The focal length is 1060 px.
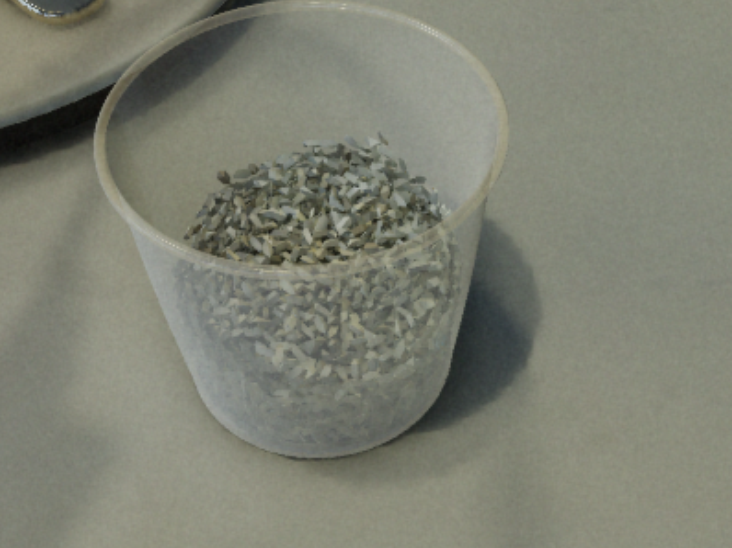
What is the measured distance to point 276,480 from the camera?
8.10 inches

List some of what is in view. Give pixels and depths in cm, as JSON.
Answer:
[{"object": "clear cup", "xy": [328, 394], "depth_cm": 18.8}]

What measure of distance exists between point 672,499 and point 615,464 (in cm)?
1.2

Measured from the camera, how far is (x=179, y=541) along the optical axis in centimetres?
19.8

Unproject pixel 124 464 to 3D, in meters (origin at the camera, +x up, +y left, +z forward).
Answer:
(-0.037, 0.047, 0.209)

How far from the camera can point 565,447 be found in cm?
20.9

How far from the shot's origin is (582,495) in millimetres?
202

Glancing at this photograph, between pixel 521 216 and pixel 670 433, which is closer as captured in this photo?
pixel 670 433

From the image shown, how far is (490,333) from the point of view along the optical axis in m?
0.228

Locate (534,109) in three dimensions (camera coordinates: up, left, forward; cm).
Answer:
(4.3, -4.4, 27.6)

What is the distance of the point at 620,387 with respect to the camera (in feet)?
0.716

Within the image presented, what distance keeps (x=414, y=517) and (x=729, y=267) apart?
95mm

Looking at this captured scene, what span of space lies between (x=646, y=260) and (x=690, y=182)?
0.096 feet

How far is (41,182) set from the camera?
262mm

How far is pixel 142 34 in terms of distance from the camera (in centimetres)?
27.3

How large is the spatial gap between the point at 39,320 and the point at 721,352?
14.7cm
